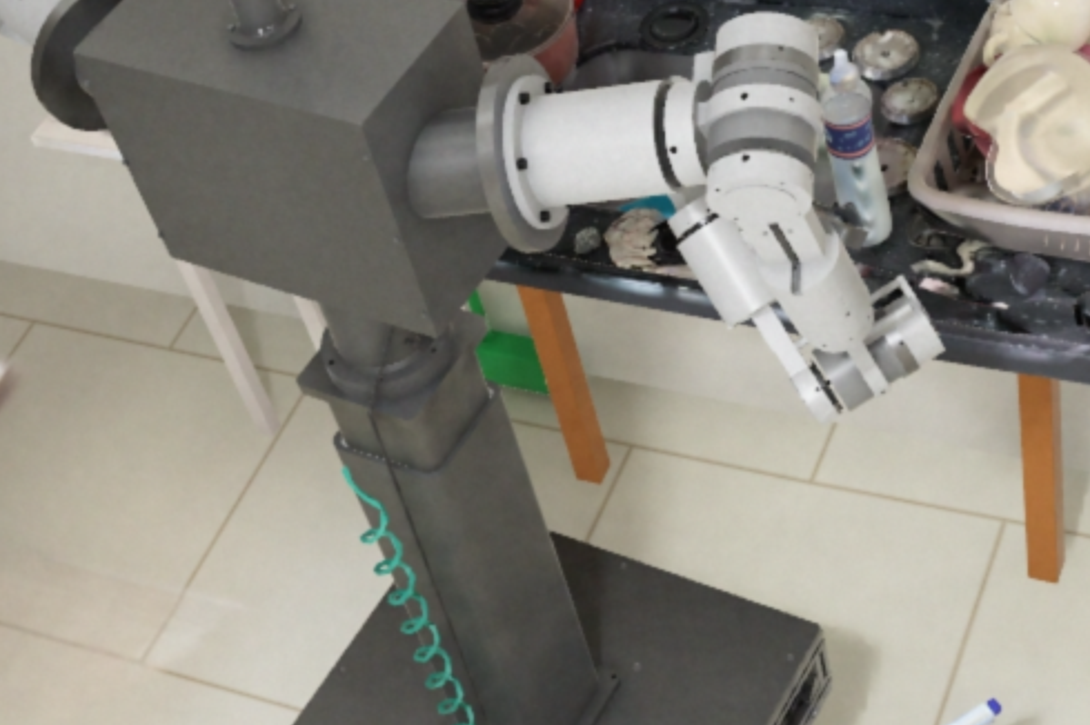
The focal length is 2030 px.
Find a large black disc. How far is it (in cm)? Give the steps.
Location: (679, 25)
Edges: (638, 34), (709, 16)
Size in the image = sqrt((709 - 638)**2 + (34 - 16)**2) = 73 px
Actual size ~ 9.5 cm
Depth = focal length * actual size / size in the image = 2030 * 9.5 / 73 = 264.2 cm
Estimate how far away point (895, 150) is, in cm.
241.0
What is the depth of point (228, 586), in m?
3.35
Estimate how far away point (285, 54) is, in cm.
172.6
